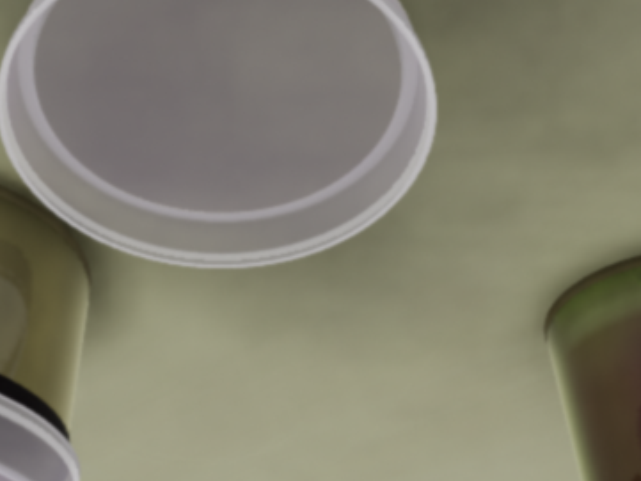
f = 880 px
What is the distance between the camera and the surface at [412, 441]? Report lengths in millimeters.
The surface at [412, 441] sits about 301 millimetres away.
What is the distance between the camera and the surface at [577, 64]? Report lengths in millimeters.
The surface at [577, 64] sits about 179 millimetres away.
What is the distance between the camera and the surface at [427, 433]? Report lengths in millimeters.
The surface at [427, 433] sits about 297 millimetres away.
